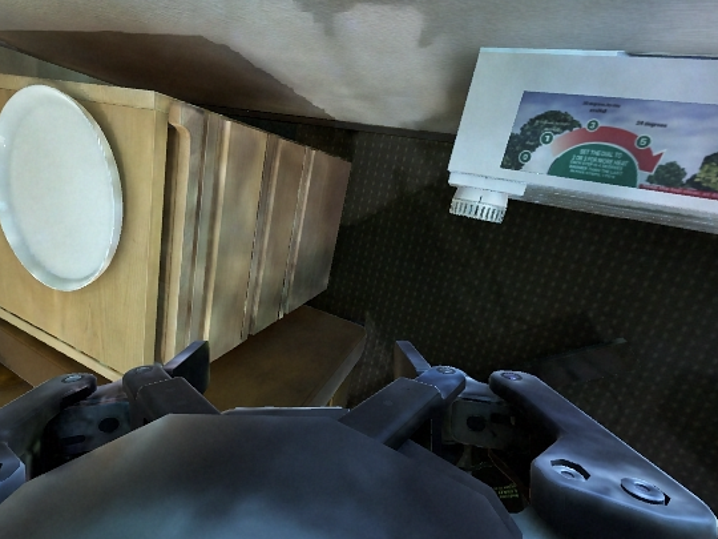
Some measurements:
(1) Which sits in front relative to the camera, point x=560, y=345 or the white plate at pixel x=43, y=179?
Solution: The white plate at pixel x=43, y=179
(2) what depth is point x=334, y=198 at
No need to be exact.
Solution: 88 centimeters
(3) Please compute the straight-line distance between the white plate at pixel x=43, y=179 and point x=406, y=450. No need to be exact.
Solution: 58 centimeters
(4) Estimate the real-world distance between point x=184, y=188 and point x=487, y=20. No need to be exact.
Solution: 36 centimeters
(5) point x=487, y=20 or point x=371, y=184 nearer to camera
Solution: Point x=487, y=20
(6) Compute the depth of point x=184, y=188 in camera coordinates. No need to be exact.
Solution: 38 centimeters
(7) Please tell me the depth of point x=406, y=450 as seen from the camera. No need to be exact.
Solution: 7 centimeters
